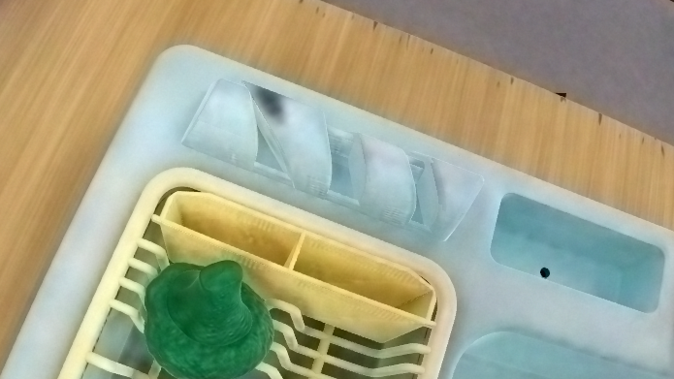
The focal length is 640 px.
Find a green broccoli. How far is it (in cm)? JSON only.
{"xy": [215, 346], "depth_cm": 21.1}
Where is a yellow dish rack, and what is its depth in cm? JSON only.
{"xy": [374, 306], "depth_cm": 23.4}
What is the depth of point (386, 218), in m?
0.253
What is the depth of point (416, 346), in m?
0.229
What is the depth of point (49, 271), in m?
0.232
